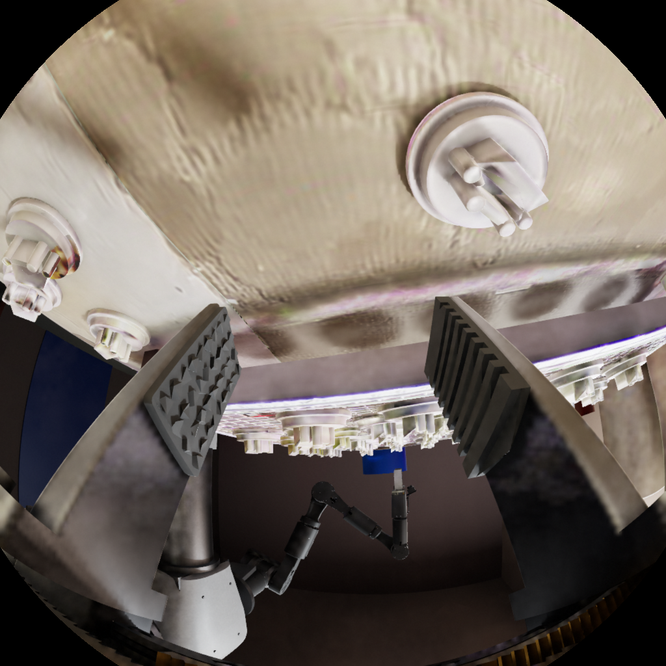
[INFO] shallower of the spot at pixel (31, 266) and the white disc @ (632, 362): spot at pixel (31, 266)
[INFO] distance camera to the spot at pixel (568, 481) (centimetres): 2.2
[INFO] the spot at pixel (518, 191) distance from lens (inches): 2.9
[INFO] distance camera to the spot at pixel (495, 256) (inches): 5.6
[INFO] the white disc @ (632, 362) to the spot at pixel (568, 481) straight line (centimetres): 30.1
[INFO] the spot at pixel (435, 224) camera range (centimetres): 12.4
